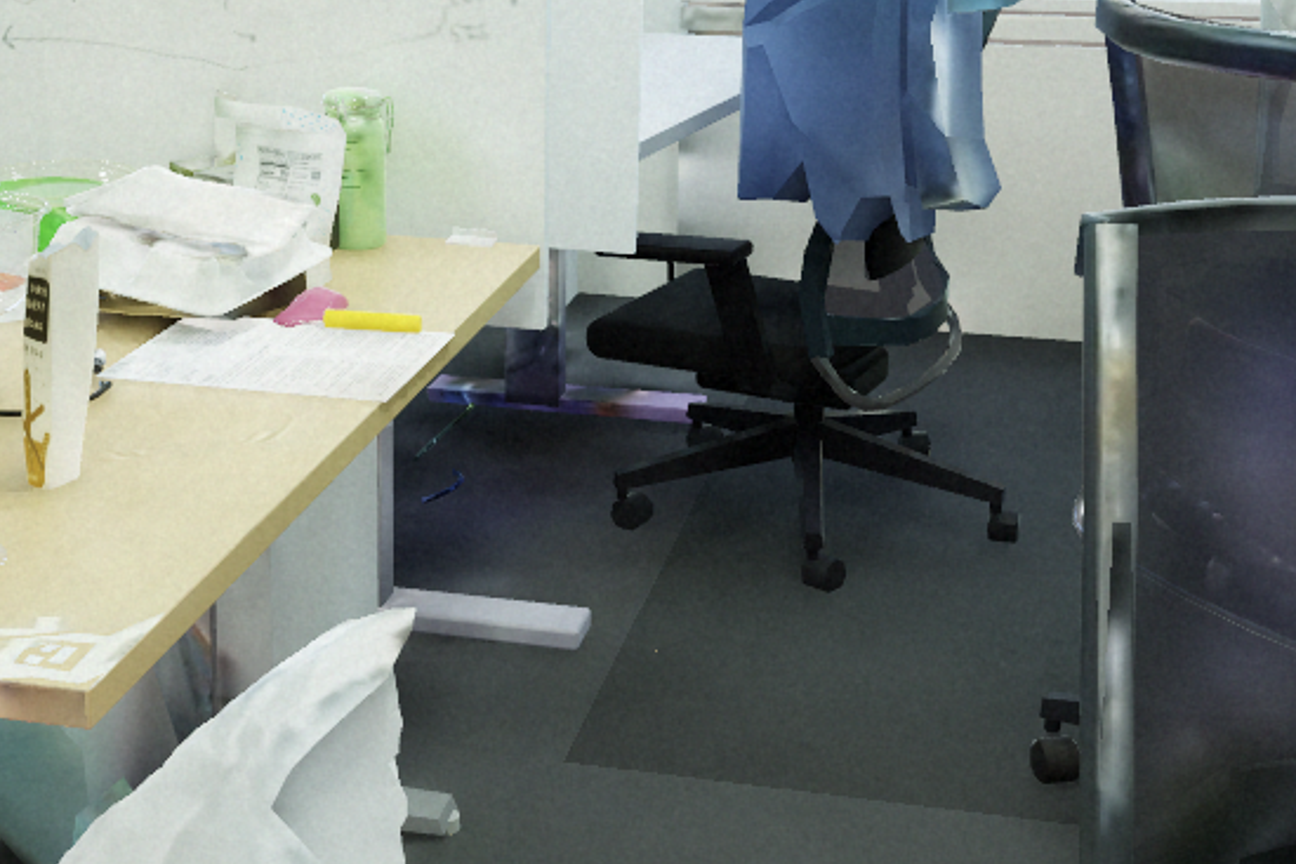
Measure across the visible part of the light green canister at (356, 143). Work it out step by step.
Physical span ≈ 18.2 cm
Edges: (356, 87), (356, 248)
Apparent span = 248 - 87 = 161 px
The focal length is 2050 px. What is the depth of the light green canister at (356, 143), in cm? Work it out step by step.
Distance from the camera = focal length · physical span / apparent span = 2050 · 18.2 / 161 = 231.7 cm
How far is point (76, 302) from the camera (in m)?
1.585
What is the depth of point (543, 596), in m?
3.243
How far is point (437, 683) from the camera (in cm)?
295.0
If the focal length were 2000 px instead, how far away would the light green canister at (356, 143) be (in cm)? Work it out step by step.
Distance from the camera = focal length · physical span / apparent span = 2000 · 18.2 / 161 = 226.1 cm
